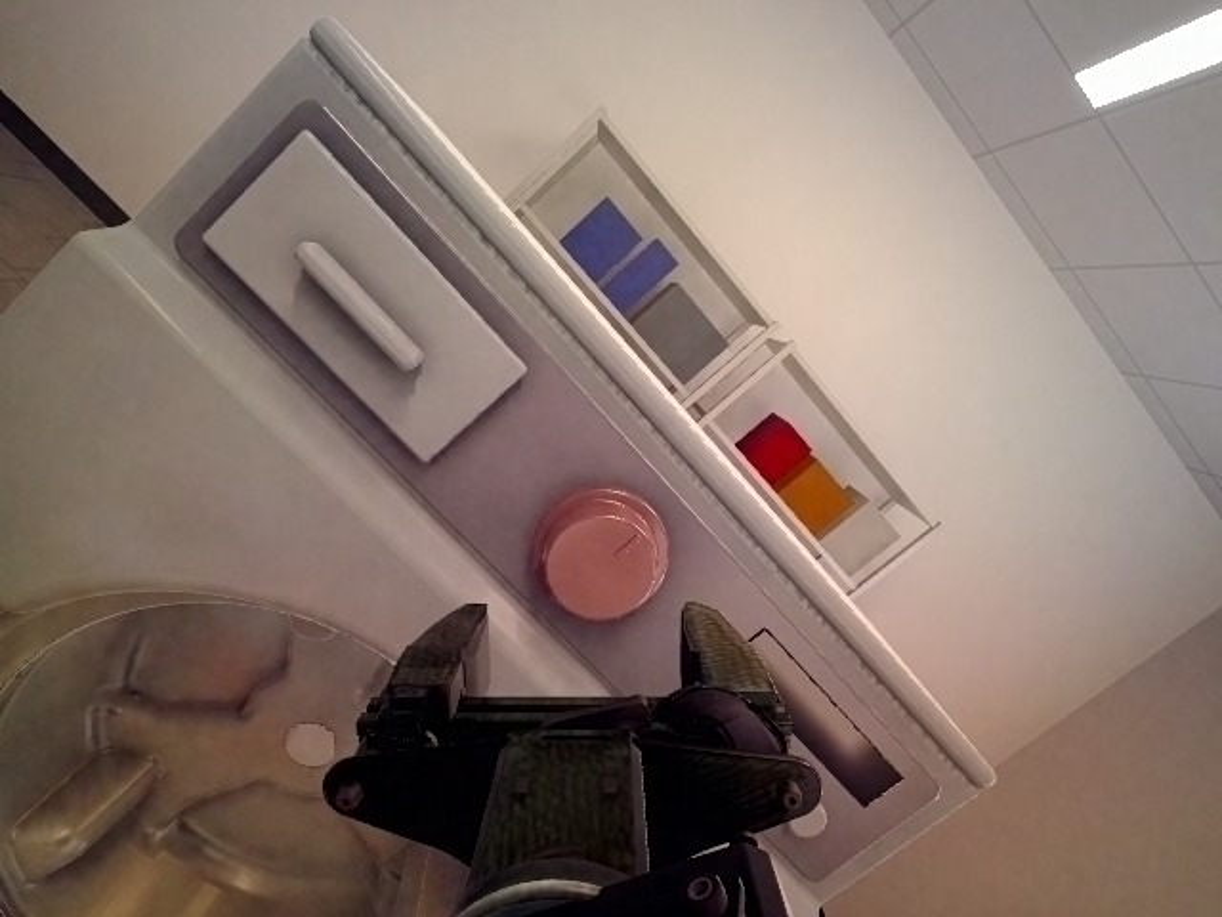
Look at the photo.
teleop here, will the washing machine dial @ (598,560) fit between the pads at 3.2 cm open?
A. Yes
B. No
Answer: B
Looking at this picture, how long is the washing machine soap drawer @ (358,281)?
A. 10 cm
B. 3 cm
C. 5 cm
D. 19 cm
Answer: A
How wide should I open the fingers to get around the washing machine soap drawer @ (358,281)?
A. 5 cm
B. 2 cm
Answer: A
